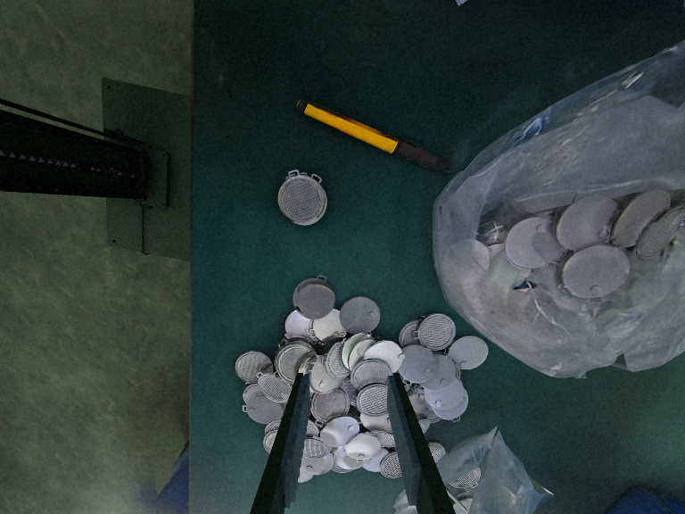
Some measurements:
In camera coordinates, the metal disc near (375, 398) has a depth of 8.4 in.
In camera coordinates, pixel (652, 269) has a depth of 6.4 in.
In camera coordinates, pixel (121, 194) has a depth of 22.6 in.
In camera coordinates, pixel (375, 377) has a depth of 8.3 in.
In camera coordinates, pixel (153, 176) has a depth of 25.9 in.
